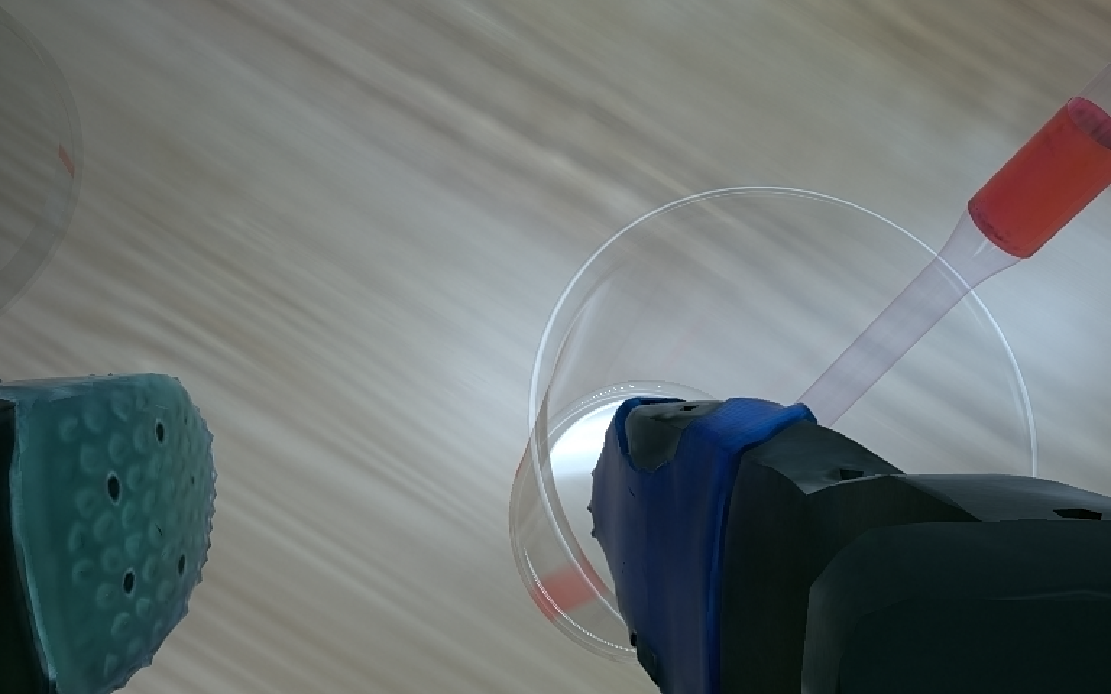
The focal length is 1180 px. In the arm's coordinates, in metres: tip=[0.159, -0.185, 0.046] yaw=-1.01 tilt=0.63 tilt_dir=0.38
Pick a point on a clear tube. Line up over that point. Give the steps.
Clear tube: at (1065, 164)
Spot straight below the gripper: (400, 570)
Gap right in the picture ~ 0.084 m
Gap up in the picture ~ 0.040 m
Picture right, in the arm's axes = (cos(yaw), sin(yaw)) = (cos(-1.01), sin(-1.01)) = (0.532, -0.847)
Picture up, in the arm's axes = (-sin(yaw), cos(yaw)) = (0.847, 0.532)
Move = gap right * picture right + gap up * picture up = 0.084 * (0.532, -0.847) + 0.040 * (0.847, 0.532) = (0.079, -0.050) m
Target = tip + move = (0.159, -0.185) + (0.079, -0.050) = (0.238, -0.235) m
Distance to move = sqrt(0.079**2 + (-0.050)**2) = 0.093 m
Lined up to begin with (within 0.02 m)? 0.093 >= 0.02, so no
